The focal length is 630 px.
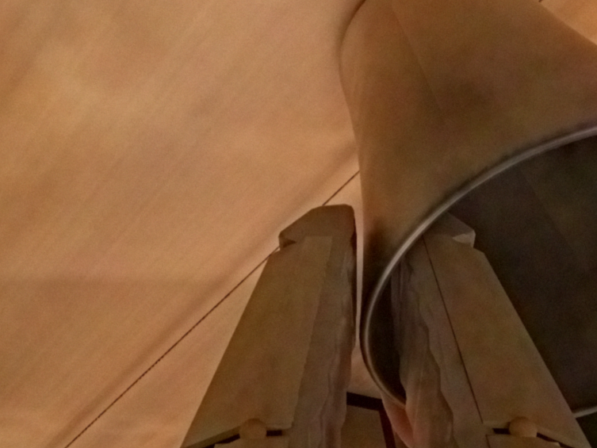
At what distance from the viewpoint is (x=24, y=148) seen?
7.43 inches

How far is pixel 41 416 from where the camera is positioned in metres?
0.296

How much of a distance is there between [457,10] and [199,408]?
3.72 inches

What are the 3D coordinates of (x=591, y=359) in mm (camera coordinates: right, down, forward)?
(64, 29, 135)

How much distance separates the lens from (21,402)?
286mm

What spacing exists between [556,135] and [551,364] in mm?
73

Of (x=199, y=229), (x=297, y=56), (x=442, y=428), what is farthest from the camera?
(x=199, y=229)

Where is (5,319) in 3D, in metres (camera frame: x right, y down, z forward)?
(-0.106, 0.034, 0.244)

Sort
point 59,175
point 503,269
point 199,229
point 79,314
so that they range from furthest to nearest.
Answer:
point 79,314 → point 199,229 → point 59,175 → point 503,269

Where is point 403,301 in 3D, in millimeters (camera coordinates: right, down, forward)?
(17, 13, 103)

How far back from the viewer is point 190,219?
21.7cm

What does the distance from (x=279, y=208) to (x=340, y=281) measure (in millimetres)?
125

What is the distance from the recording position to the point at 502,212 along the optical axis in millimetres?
163

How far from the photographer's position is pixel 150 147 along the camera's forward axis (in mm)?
193

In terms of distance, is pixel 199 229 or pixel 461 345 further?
pixel 199 229

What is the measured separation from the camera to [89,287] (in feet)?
0.776

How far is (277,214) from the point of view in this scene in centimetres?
22.0

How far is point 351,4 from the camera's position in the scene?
164 mm

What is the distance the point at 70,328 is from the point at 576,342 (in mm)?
187

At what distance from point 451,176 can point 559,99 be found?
2.0cm

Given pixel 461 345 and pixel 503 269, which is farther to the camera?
pixel 503 269

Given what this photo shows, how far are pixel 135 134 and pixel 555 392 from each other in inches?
5.61

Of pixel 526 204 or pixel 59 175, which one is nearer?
pixel 526 204
